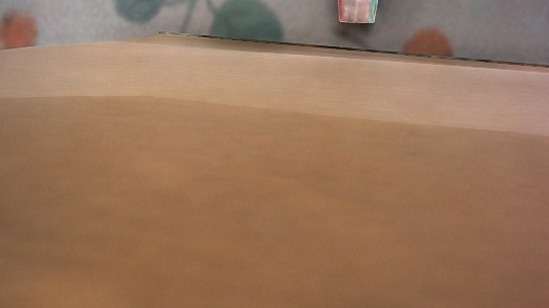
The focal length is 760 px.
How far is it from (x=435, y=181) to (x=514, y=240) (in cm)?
1.5

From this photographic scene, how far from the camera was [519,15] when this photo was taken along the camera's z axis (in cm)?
26.4

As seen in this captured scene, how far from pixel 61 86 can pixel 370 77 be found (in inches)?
2.67

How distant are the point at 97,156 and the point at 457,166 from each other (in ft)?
0.125

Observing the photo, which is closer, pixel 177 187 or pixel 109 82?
pixel 177 187

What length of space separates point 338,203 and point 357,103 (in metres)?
0.052

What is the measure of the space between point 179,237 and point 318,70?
116 mm

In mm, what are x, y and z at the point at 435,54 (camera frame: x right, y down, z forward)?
(58, -36, 274)

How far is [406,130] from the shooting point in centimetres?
9.5

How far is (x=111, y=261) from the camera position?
0.056 meters

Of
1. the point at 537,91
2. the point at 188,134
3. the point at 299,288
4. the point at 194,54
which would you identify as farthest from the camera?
the point at 194,54

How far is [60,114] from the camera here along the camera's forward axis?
0.099 m

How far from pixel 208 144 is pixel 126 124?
0.014 m

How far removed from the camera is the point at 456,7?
0.882ft

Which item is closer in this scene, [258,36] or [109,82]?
[109,82]

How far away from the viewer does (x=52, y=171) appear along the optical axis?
0.250ft

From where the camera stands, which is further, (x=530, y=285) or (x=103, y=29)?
(x=103, y=29)

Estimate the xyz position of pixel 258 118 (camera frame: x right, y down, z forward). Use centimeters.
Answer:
(-0.2, -0.5, 10.0)

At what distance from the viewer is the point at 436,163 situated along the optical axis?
0.081 meters

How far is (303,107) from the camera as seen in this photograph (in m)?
0.110

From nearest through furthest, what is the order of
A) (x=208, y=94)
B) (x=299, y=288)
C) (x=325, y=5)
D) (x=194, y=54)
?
(x=299, y=288)
(x=208, y=94)
(x=194, y=54)
(x=325, y=5)

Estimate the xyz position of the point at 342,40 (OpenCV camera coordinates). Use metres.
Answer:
(0.025, -0.042, 0.282)

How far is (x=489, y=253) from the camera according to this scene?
5.9 cm
